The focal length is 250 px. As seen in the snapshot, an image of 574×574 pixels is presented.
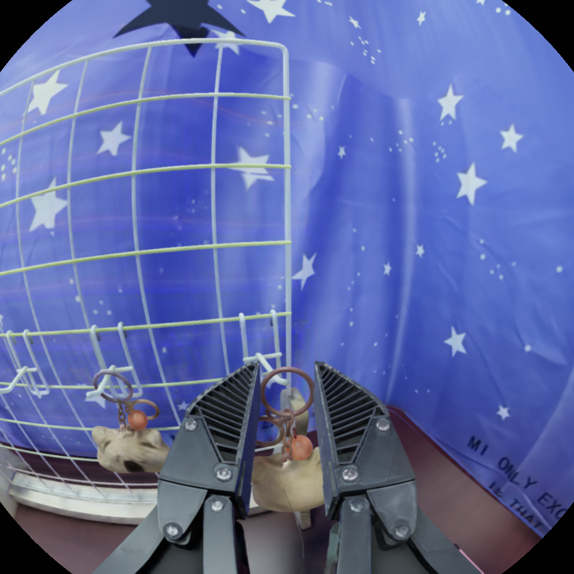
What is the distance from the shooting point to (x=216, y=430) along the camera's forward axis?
7.3 centimetres

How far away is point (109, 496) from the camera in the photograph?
0.577 ft

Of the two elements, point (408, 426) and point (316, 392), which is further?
point (408, 426)

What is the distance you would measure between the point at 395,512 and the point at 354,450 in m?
0.027

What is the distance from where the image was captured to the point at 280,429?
0.123m

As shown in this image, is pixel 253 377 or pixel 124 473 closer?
pixel 253 377

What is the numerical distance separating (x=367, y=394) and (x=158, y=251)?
13.6 cm

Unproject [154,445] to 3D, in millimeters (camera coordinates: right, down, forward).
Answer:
(-98, 118, 139)

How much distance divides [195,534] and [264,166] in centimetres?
17.4

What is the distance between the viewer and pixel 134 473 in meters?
0.250

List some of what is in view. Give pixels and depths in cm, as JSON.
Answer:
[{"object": "beige plush keychain", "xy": [299, 454], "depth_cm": 11.1}, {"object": "white wire grid display rack", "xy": [120, 504], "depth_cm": 17.2}]

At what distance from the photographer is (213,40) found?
101mm

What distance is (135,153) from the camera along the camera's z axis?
11.6 centimetres

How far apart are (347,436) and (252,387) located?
0.144 feet

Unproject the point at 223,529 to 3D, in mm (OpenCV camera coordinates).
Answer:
(-15, 59, 38)

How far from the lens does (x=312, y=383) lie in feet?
0.401

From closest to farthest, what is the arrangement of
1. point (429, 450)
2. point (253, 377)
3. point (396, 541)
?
point (396, 541) → point (253, 377) → point (429, 450)

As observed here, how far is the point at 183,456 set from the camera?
0.197 ft
